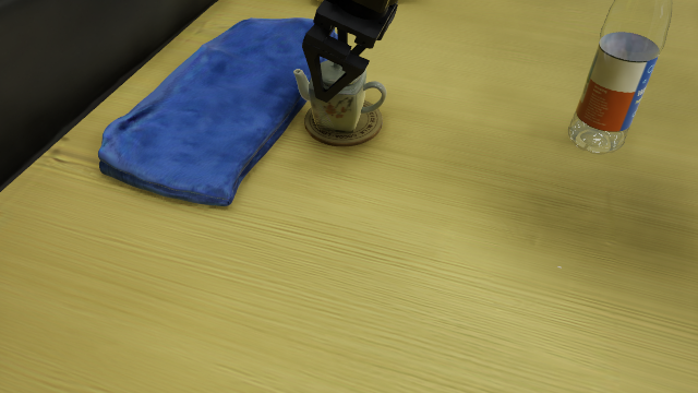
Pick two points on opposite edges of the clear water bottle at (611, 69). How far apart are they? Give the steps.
Physical size ≈ 6.0 cm
Edge pixels: (591, 63), (647, 82)
Apparent size = √((647 - 591)² + (82 - 63)²) = 59 px
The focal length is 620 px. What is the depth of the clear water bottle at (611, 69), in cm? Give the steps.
Depth = focal length × physical size / apparent size = 620 × 6.0 / 59 = 63.1 cm
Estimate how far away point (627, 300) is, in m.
0.563
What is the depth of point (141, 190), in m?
0.676
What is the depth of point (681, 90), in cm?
80.5
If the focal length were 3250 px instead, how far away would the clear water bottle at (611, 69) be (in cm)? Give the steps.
Depth = focal length × physical size / apparent size = 3250 × 6.0 / 59 = 330.5 cm
